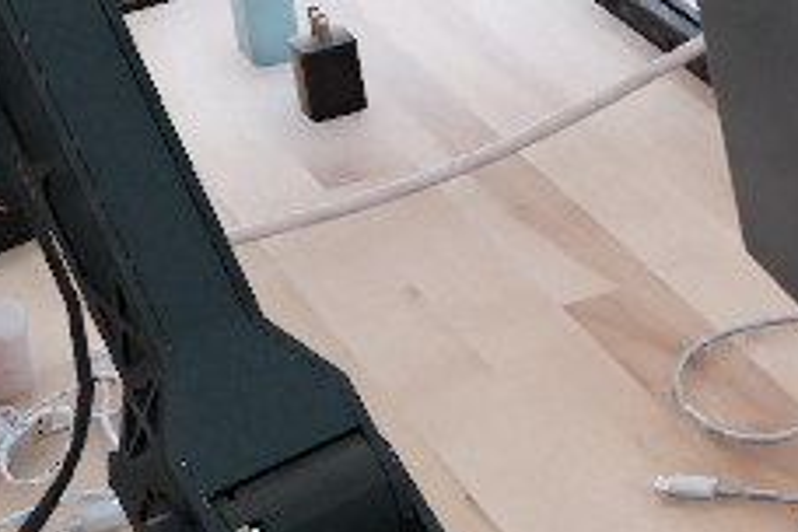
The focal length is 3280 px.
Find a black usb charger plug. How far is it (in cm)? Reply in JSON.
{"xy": [330, 78], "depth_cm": 166.1}
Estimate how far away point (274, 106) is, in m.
1.705
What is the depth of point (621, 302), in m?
1.425
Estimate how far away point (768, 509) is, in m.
1.247
